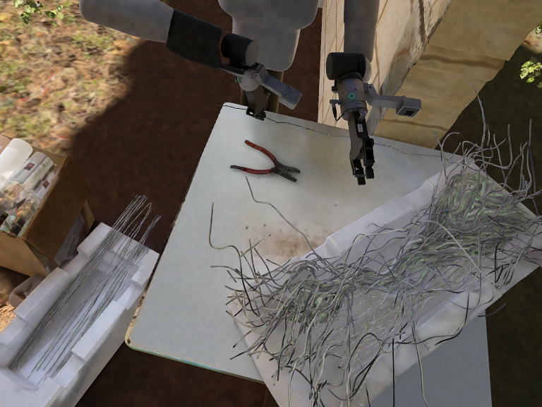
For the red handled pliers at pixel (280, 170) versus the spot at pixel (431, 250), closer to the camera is the spot at pixel (431, 250).
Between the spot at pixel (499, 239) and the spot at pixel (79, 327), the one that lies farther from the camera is the spot at pixel (79, 327).
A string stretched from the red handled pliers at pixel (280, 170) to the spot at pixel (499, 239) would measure 1.9 ft.
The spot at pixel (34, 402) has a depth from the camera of 4.3 ft.
